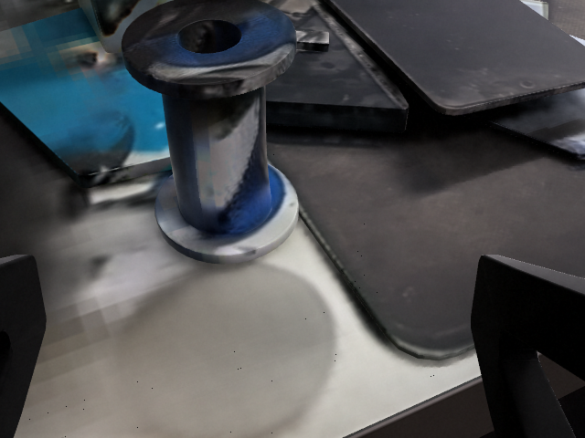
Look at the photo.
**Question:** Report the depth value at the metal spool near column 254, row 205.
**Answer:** 19.4 centimeters

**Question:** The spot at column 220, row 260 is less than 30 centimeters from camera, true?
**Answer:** yep

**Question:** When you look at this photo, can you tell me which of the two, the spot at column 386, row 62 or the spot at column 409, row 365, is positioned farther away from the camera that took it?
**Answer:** the spot at column 386, row 62

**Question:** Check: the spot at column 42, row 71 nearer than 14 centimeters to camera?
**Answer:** nope

